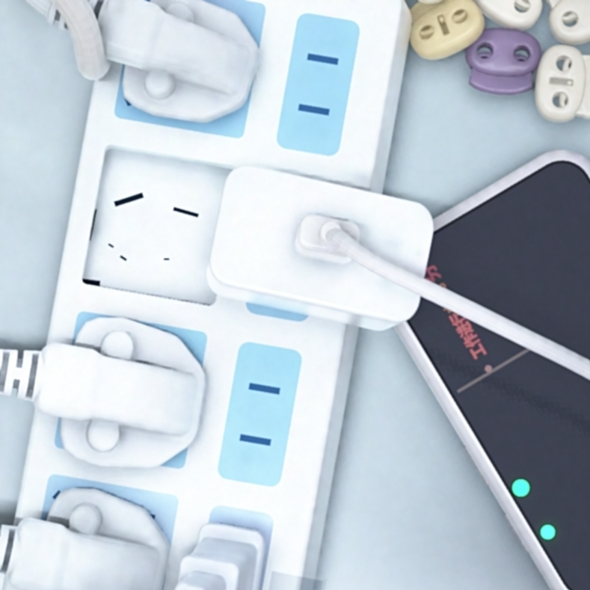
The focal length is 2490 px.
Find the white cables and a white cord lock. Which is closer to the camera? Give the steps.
White cables: at (75, 13), depth ≈ 57.1 cm
White cord lock: at (586, 100), depth ≈ 63.9 cm
Comparison: 57.1 < 63.9
Closer: white cables
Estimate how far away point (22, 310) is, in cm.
64.4
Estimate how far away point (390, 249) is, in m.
0.565
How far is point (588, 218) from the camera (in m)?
0.623
